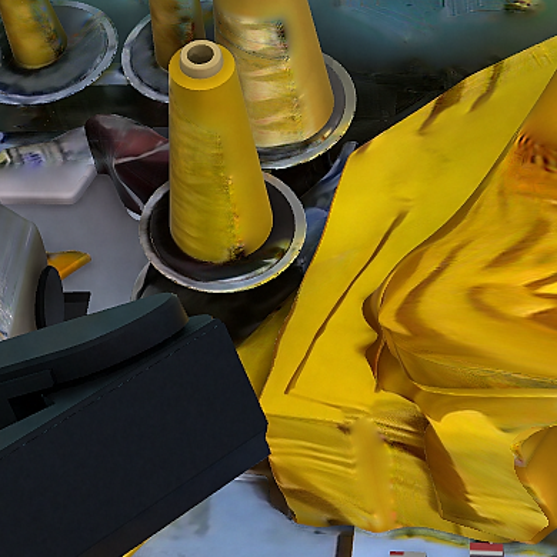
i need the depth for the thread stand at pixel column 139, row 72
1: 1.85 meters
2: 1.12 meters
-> 1
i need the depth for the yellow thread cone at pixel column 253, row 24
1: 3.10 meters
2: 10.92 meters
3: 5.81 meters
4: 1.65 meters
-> 4
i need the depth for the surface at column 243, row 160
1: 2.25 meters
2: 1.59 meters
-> 2
